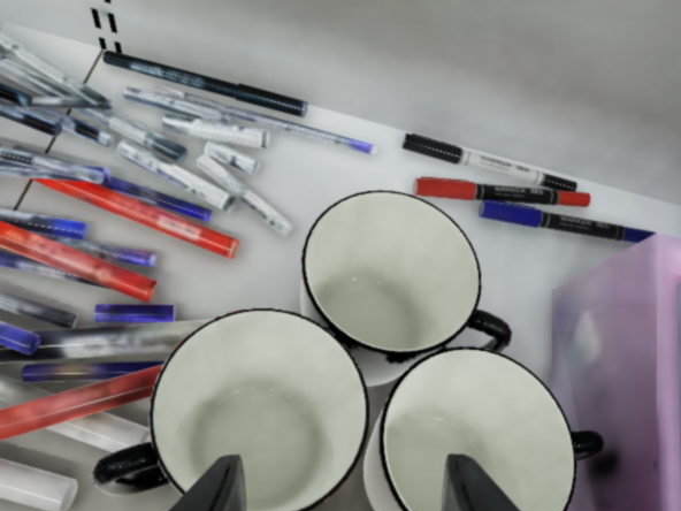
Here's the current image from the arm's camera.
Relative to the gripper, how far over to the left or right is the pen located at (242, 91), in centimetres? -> 7.4 centimetres left.
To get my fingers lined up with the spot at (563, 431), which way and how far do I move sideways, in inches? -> 4.0 inches right.
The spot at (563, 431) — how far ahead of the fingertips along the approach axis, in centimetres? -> 14.9 centimetres.
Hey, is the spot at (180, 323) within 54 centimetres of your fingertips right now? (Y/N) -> Y.
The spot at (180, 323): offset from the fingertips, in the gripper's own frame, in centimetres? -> 9.6 centimetres left, 10.5 centimetres down, 22.8 centimetres forward.
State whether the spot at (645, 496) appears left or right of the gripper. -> Right.
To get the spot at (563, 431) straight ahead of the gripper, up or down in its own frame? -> Down.
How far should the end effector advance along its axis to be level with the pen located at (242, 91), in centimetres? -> 38.0 centimetres.
